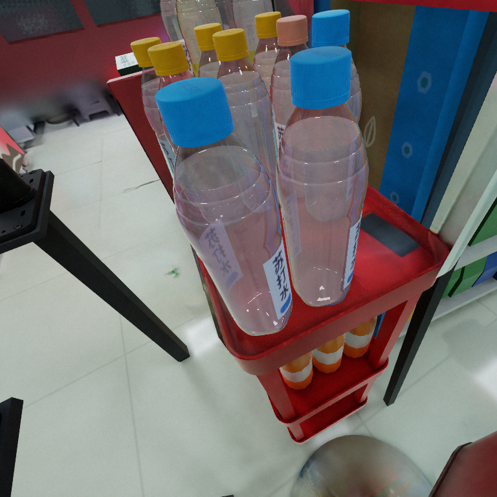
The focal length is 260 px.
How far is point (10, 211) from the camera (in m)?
0.401
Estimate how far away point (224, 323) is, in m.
0.252
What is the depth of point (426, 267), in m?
0.277
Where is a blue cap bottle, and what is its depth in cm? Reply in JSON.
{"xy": [321, 261], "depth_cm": 19.7}
